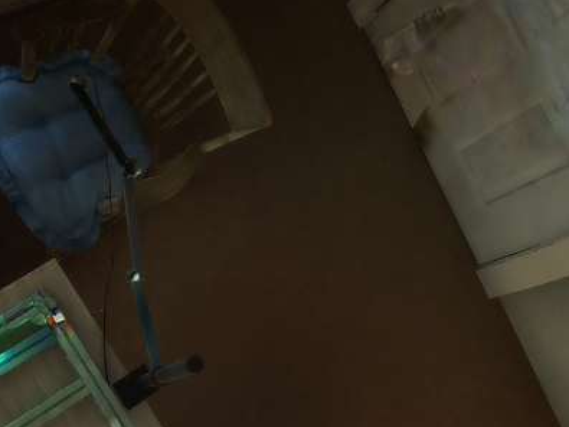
**Depth of the spot at pixel x=6, y=159 from the viewer? Measure in cm. A rough figure will do.**
264 centimeters

**How far from the camera would you say the rocking chair near x=189, y=0 is? Measure in cm. A rough figure will do.**
243 centimeters

**How far back from the lens is the spot at pixel x=36, y=378? Measure in cm. A rough figure will do.**
231 centimeters

